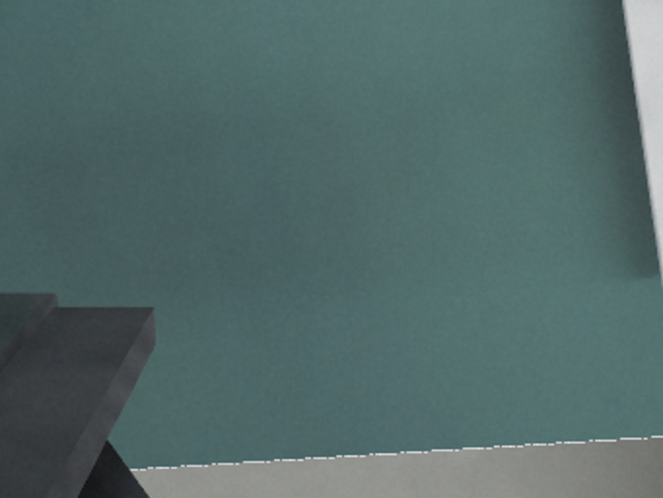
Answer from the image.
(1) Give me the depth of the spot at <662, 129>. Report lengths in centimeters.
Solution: 22.8 centimeters.
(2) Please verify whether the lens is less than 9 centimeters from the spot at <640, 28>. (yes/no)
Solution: No.
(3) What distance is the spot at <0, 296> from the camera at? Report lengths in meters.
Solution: 0.086 meters.
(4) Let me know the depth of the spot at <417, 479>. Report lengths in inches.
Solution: 49.4 inches.
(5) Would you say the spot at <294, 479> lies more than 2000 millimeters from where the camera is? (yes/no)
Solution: No.
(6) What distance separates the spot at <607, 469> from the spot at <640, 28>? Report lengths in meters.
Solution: 1.032 meters.
